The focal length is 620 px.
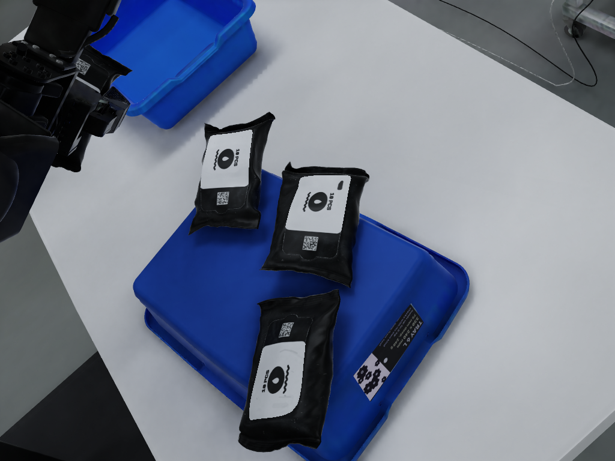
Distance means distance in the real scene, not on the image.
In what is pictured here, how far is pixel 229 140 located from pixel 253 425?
303 millimetres

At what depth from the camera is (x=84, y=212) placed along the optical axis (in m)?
0.887

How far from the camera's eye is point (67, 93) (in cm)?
46.9

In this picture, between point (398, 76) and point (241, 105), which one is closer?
point (398, 76)

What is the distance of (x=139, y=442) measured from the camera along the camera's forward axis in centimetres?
126.9

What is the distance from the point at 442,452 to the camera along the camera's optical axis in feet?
1.805

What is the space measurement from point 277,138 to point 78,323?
1.259 metres

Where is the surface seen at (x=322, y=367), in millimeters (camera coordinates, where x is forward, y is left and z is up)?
(513, -12, -112)

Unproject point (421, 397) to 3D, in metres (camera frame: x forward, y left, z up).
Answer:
(0.582, -0.107, -0.155)

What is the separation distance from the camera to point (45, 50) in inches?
17.12

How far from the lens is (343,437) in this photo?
1.850ft

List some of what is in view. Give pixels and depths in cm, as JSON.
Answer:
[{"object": "black packet", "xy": [316, 222], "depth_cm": 58.9}]

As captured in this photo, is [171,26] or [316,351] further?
[171,26]

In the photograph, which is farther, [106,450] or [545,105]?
[106,450]

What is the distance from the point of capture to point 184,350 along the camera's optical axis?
0.700 m

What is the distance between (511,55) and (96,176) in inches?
50.49

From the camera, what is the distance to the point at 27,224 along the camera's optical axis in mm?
2158

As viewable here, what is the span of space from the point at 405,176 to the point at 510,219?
5.26 inches
